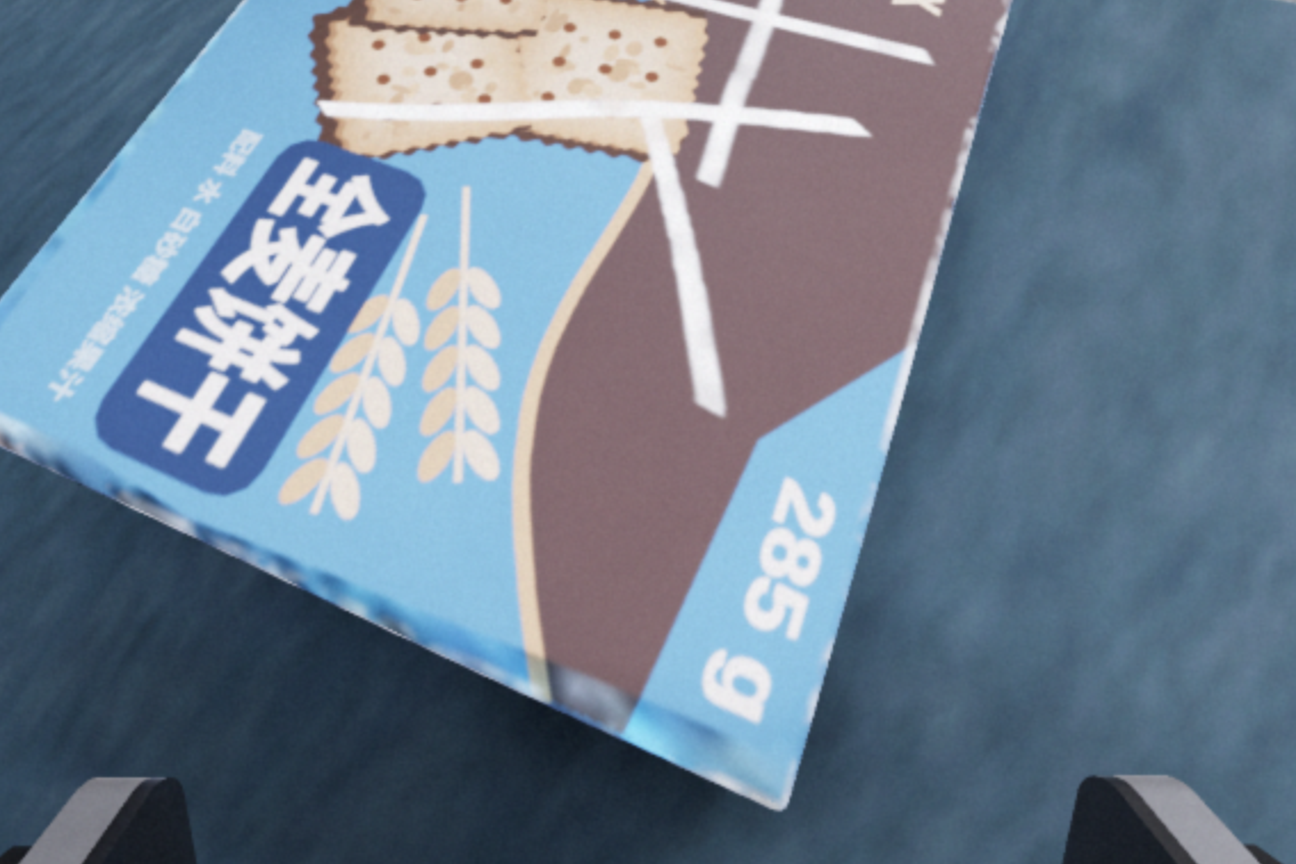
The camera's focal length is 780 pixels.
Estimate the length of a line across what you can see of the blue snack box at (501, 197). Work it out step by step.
True size ≈ 14.1 cm
Opposite edges: (197, 57), (905, 384)
Size in pixels = √((905 − 197)² + (384 − 57)²) = 780 px
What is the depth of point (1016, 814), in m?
0.139
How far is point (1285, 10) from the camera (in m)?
0.219
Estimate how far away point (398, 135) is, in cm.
14.2
